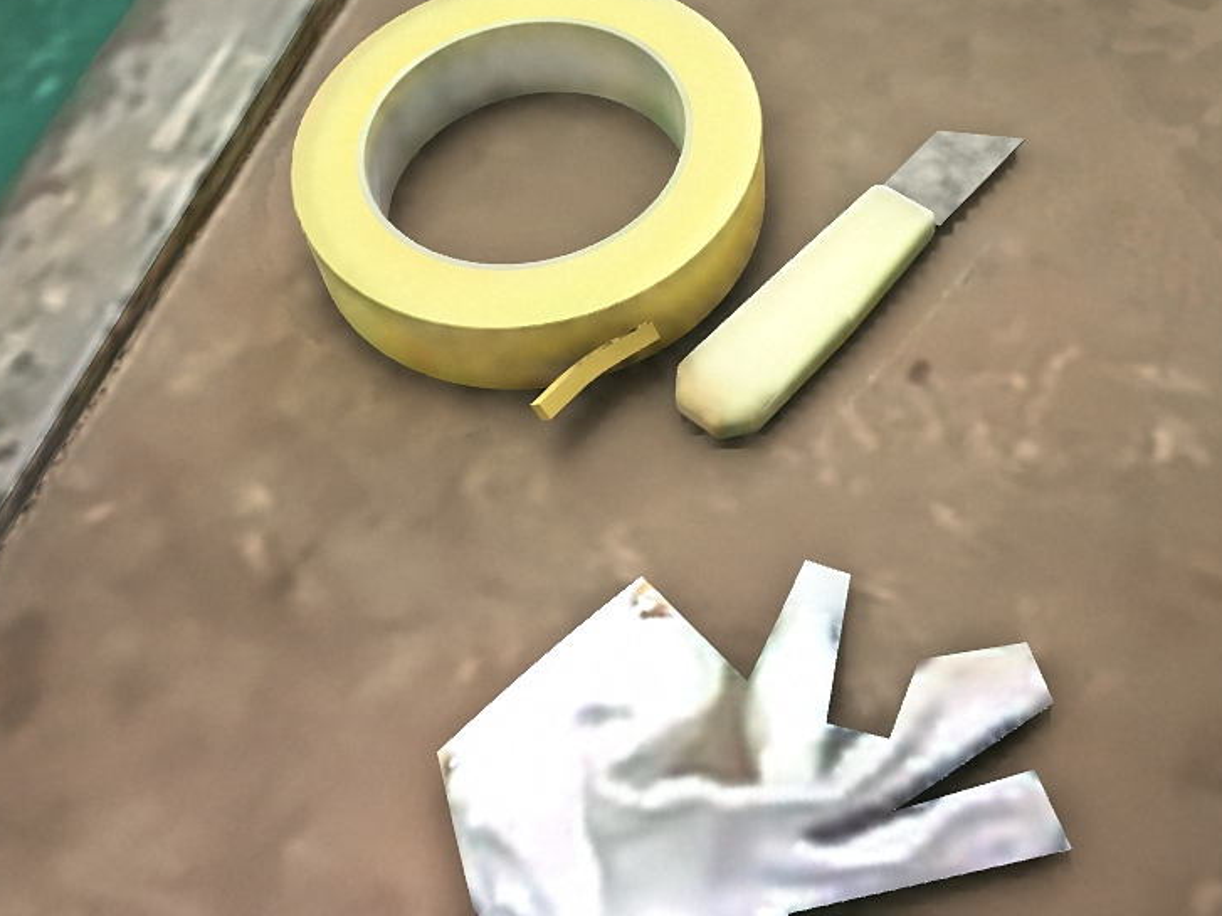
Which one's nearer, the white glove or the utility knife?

The white glove

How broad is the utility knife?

Roughly 21 mm

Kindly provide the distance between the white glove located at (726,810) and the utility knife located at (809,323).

Roughly 114 mm

